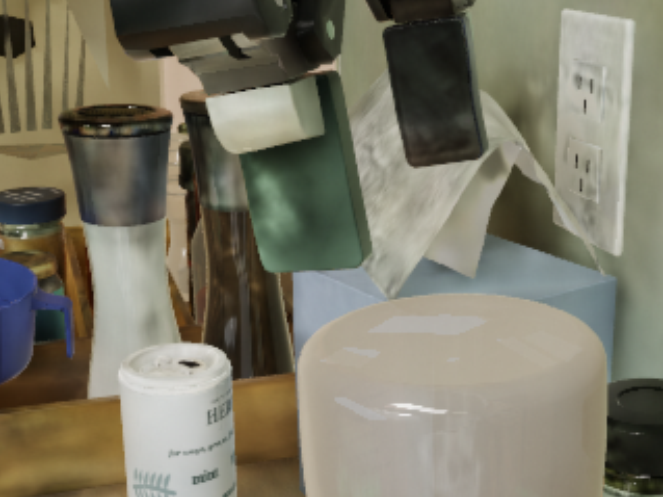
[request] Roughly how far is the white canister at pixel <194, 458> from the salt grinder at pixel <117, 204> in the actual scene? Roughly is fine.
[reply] Around 18 centimeters.
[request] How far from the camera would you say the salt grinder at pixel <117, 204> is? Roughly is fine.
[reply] That's 63 centimeters.
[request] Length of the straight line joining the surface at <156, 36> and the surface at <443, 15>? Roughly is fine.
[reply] Estimated: 12 centimeters.
